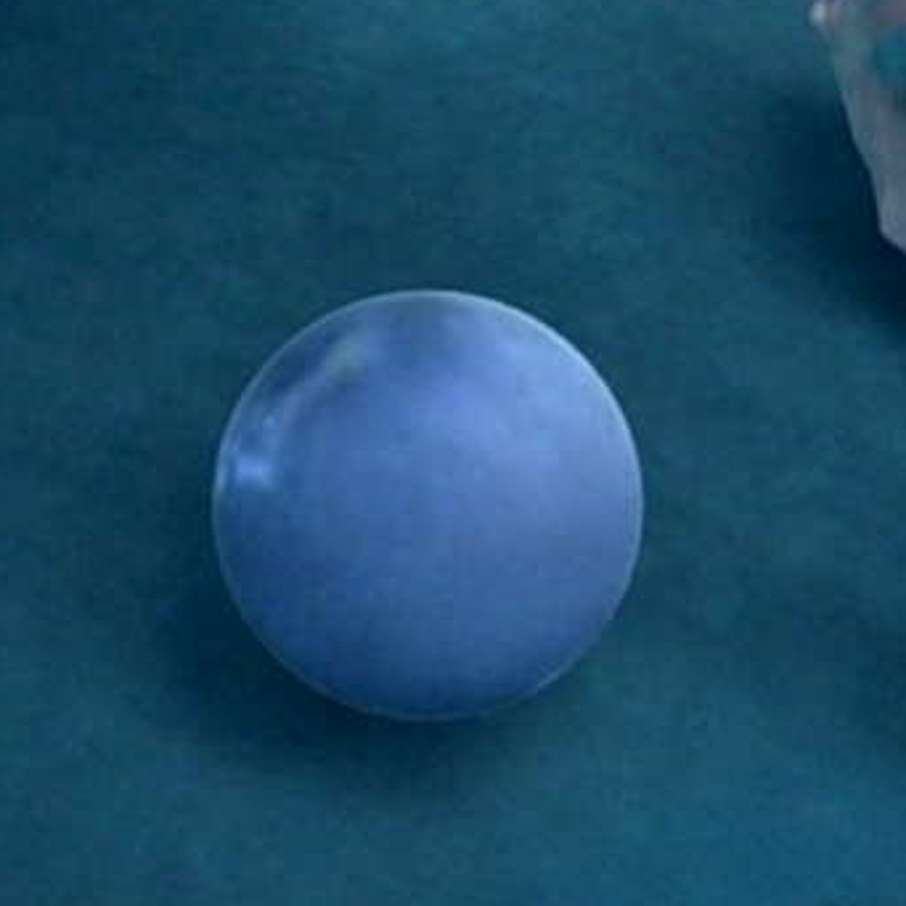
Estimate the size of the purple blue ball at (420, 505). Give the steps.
Real size ~ 5.9 cm
Edge pixels: (212, 505), (643, 505)
Apparent size = 643 - 212 = 431 px
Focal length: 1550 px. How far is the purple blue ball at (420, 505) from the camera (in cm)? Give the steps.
Depth = focal length * real size / apparent size = 1550 * 5.9 / 431 = 21.2 cm
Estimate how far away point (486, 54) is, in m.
0.390
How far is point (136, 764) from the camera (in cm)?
22.1
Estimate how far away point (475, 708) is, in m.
0.215
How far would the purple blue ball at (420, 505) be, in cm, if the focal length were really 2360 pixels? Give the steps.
Depth = focal length * real size / apparent size = 2360 * 5.9 / 431 = 32.3 cm
